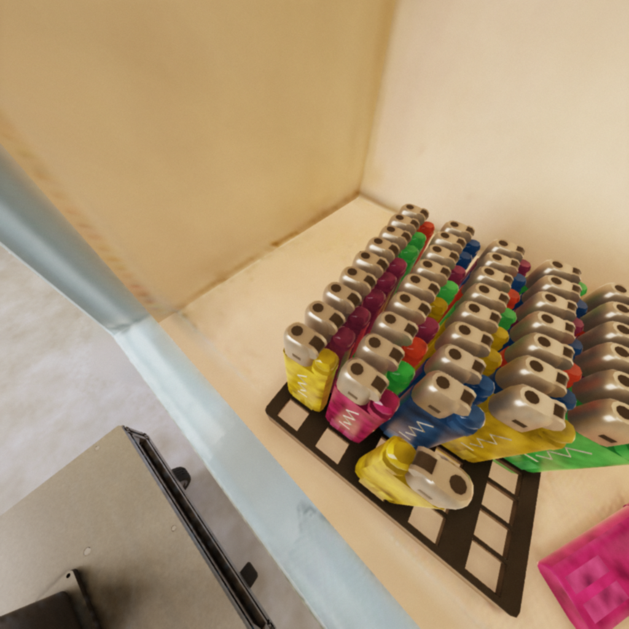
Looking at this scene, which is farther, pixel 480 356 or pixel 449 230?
pixel 449 230

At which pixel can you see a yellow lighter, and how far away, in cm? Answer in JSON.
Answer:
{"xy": [417, 476], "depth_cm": 7.2}

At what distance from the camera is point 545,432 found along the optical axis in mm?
86

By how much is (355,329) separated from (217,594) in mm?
662

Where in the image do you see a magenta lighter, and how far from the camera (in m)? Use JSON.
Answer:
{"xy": [351, 400], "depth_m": 0.095}

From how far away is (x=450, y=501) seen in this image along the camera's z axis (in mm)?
67

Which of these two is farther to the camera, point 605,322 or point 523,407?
point 605,322

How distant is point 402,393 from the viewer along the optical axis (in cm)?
12.5

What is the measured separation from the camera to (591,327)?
0.378 feet

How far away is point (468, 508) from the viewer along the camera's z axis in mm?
117

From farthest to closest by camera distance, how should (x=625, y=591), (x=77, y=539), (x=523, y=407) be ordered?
(x=77, y=539) → (x=625, y=591) → (x=523, y=407)

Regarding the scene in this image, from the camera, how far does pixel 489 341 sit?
0.315ft

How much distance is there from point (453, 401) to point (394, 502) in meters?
0.06

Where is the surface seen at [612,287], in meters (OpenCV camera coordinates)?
(0.137, -0.012, 0.115)

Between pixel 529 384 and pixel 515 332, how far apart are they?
0.098 ft

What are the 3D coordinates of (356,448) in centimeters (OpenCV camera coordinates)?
(2.2, 7.0, 13.0)

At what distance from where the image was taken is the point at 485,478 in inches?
4.91

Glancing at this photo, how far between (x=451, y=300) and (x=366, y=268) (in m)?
0.04

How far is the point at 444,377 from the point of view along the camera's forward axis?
0.09 meters
